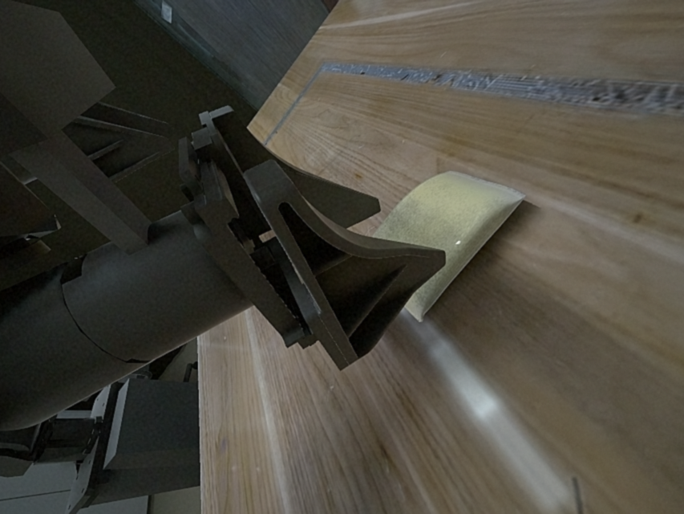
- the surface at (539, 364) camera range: 0.134m
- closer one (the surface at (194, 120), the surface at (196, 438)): the surface at (196, 438)
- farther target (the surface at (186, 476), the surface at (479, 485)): the surface at (186, 476)
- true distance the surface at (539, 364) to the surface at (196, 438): 0.630m
